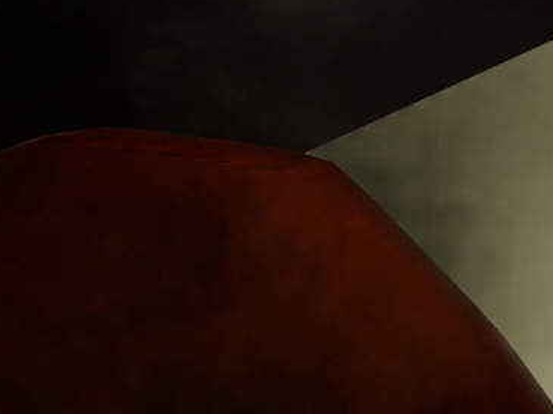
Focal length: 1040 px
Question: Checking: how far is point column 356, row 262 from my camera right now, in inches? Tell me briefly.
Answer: In this image, the depth of point column 356, row 262 is roughly 3.1 inches.

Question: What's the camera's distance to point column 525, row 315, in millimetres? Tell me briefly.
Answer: From where the picture was taken, point column 525, row 315 is about 238 millimetres away.

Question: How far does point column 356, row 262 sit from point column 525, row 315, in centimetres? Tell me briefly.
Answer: Measured in 3D, the distance from point column 525, row 315 to point column 356, row 262 is 16.7 centimetres.

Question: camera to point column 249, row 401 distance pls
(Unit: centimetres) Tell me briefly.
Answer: The camera is separated from point column 249, row 401 by 7.8 centimetres.

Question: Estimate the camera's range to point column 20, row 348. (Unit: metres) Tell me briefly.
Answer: Along the camera's viewing axis, point column 20, row 348 is 0.073 metres out.

